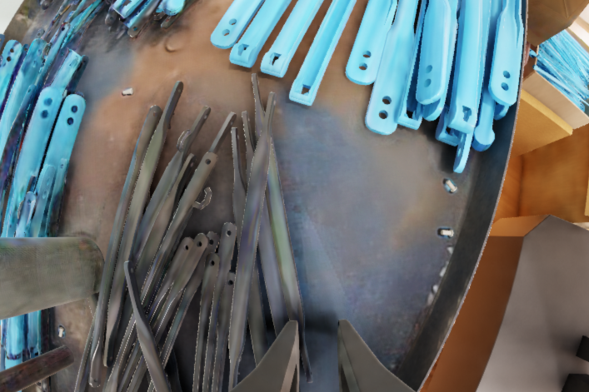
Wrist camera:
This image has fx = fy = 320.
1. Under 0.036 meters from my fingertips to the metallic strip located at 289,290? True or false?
true
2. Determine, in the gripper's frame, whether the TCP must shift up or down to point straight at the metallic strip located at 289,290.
up
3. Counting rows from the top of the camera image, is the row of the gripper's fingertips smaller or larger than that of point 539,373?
smaller
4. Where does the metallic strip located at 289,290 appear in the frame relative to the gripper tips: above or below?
above
